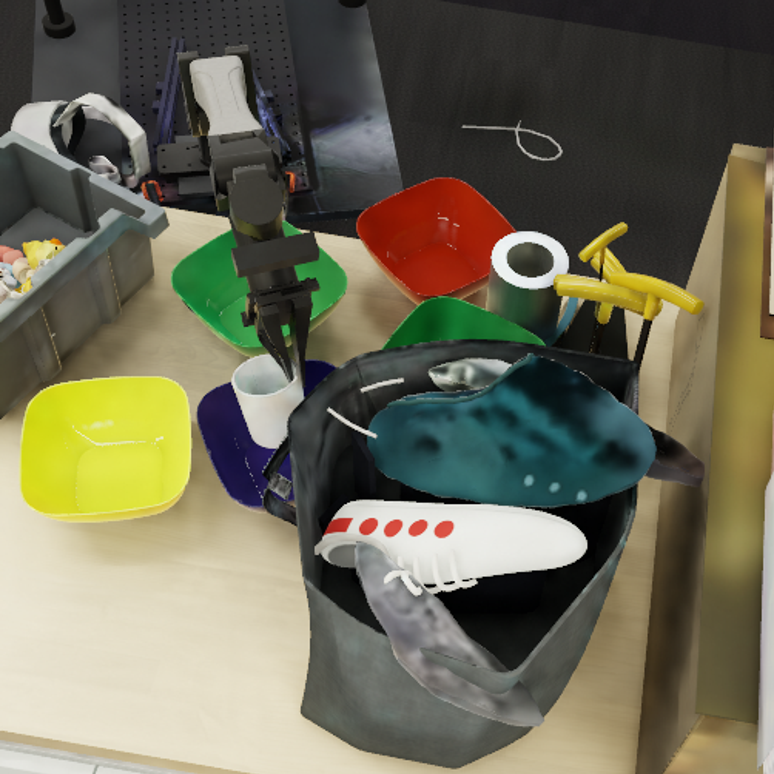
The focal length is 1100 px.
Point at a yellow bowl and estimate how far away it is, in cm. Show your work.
Location: (102, 430)
Opposite edges: (20, 449), (190, 449)
Span in the image = 190 - 20 = 170 px
Real span ≈ 19.6 cm
Distance = focal length · real span / span in the image = 1100 · 19.6 / 170 = 126.8 cm
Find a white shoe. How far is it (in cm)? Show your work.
Location: (458, 555)
Opposite edges: (449, 590), (452, 504)
Span in the image = √((452 - 449)² + (590 - 504)²) = 86 px
Real span ≈ 8.7 cm
Distance = focal length · real span / span in the image = 1100 · 8.7 / 86 = 111.3 cm
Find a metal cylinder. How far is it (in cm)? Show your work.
Location: (535, 253)
Opposite edges: (517, 325), (535, 232)
Span in the image = √((535 - 517)² + (325 - 232)²) = 95 px
Real span ≈ 12.3 cm
Distance = focal length · real span / span in the image = 1100 · 12.3 / 95 = 142.4 cm
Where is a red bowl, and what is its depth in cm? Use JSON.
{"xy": [413, 253], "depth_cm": 162.1}
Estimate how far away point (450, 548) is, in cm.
104.8
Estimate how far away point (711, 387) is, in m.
1.169
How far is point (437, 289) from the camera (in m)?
1.587
